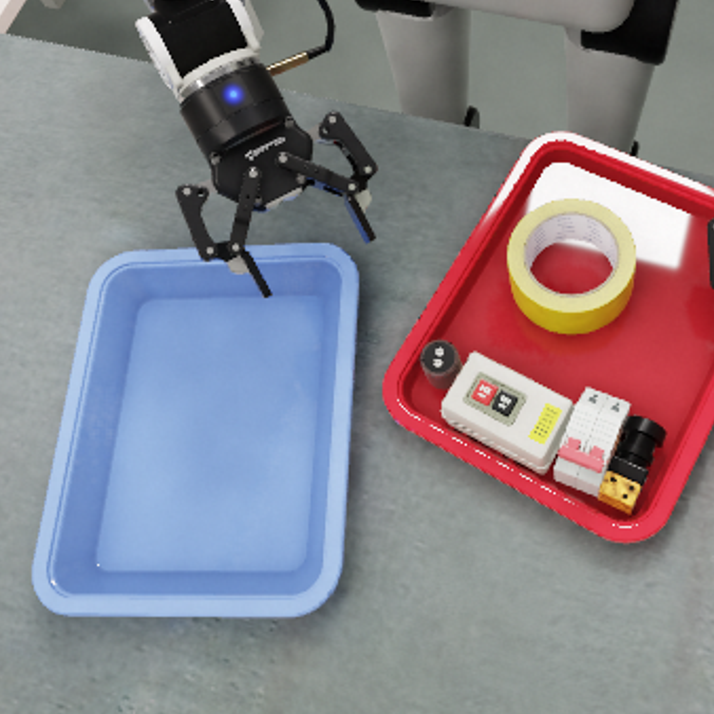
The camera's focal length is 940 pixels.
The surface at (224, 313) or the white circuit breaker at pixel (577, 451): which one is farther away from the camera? The surface at (224, 313).
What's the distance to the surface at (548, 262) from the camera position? ~0.845 meters.
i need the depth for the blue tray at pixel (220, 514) ~0.827 meters.
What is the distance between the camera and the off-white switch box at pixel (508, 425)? ~0.749 meters.
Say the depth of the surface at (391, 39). ~1.073 meters.
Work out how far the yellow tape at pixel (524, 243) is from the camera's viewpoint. ~0.800 meters.
